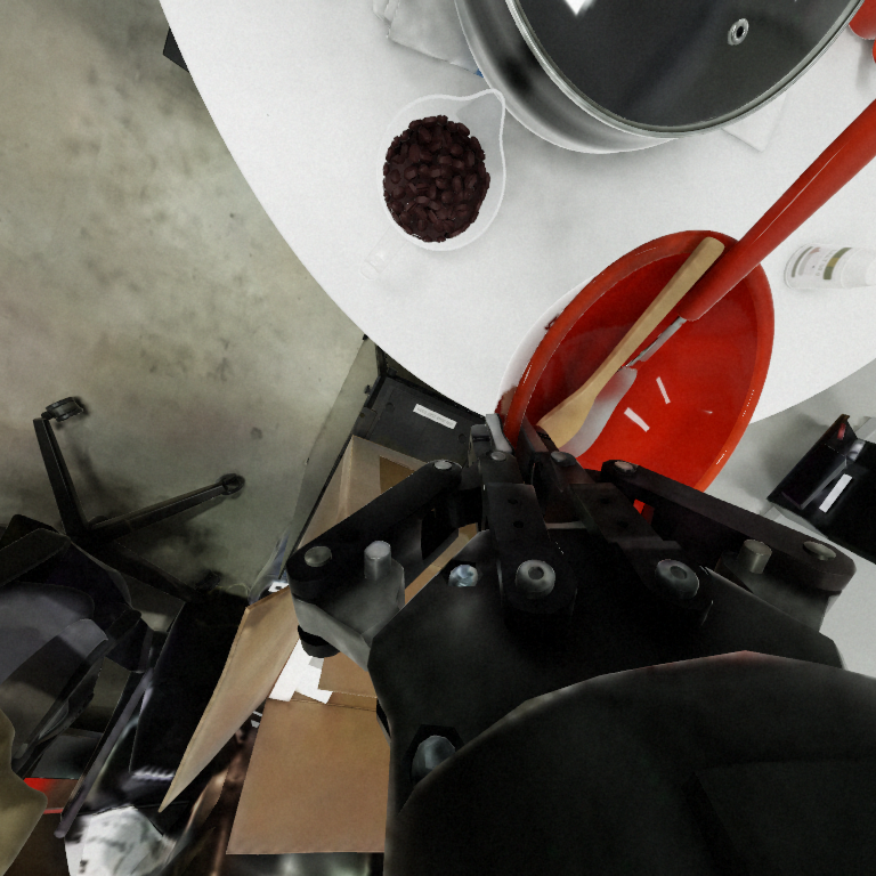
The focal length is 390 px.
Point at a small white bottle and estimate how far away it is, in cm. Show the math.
Location: (866, 266)
Endpoints: (838, 245), (838, 289)
Apparent size = 289 - 245 = 44 px
Real size ≈ 4.1 cm
Distance from the camera = focal length × real size / apparent size = 390 × 4.1 / 44 = 36.3 cm
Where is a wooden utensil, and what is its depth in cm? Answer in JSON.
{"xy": [676, 288], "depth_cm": 15.5}
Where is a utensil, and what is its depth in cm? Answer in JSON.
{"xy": [817, 184], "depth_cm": 13.1}
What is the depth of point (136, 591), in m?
1.24
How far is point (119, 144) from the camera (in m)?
0.79
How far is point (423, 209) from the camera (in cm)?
27.0
